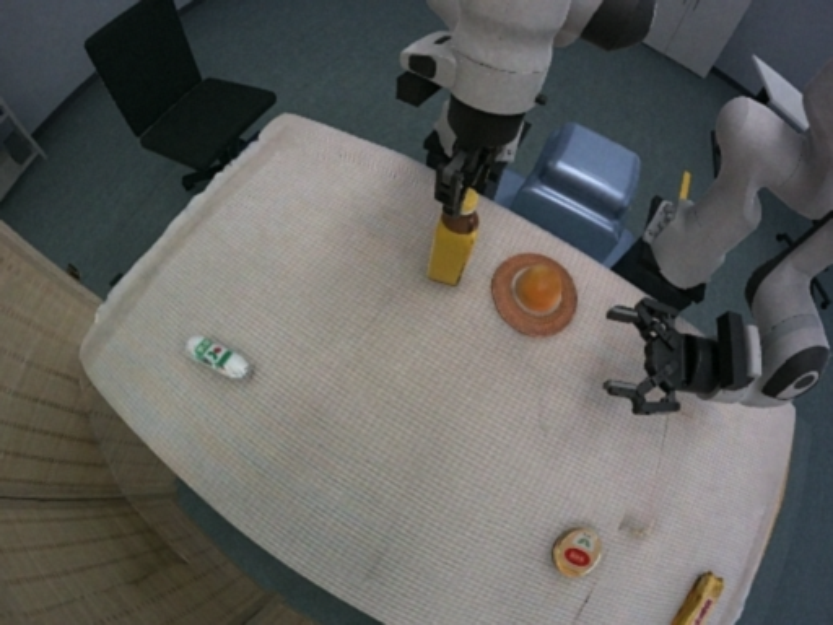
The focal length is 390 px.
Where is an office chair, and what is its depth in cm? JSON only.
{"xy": [155, 108], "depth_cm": 116.5}
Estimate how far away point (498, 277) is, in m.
0.651
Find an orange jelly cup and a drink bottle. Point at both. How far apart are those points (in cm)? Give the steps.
Orange jelly cup: at (527, 288), depth ≈ 60.6 cm
Drink bottle: at (446, 270), depth ≈ 59.8 cm
Gap across the image ≈ 13.5 cm
Depth gap = 60.6 - 59.8 = 0.8 cm
Distance = √(gap across the image² + depth gap²) = √(13.5² + 0.8²) = 13.5 cm
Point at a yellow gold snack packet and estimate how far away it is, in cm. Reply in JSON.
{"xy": [689, 614], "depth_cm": 40.5}
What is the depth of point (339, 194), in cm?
70.9
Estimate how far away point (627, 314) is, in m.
0.430
